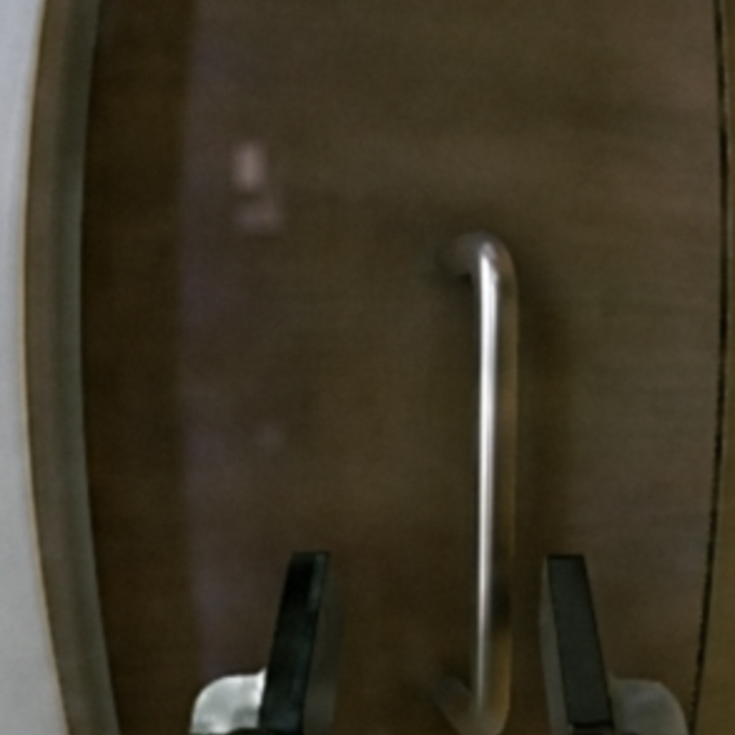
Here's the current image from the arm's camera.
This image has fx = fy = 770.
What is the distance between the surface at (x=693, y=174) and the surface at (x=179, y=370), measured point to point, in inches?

5.2 in.

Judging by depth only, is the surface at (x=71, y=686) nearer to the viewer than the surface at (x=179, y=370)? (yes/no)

Yes.

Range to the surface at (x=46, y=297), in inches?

5.5 in.

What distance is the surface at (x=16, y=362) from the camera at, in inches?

4.8 in.

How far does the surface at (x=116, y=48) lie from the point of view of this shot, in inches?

5.9 in.

